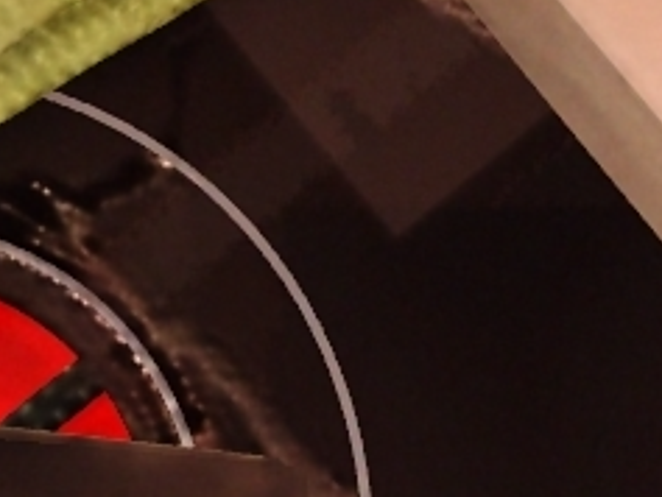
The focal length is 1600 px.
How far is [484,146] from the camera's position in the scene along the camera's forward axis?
0.501 feet

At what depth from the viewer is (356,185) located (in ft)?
0.504

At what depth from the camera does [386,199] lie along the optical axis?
15.3cm

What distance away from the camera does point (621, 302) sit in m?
0.150

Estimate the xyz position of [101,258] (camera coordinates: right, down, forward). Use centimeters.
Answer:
(-2.1, 0.1, 15.5)

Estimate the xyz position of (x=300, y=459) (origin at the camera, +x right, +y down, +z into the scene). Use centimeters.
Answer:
(-0.3, 2.0, 15.2)

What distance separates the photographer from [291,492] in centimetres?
8.7

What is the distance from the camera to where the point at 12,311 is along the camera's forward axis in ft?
0.511

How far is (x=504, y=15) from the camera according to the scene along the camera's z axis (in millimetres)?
153

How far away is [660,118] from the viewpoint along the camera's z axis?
15.5 cm

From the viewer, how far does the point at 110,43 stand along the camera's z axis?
0.505 feet
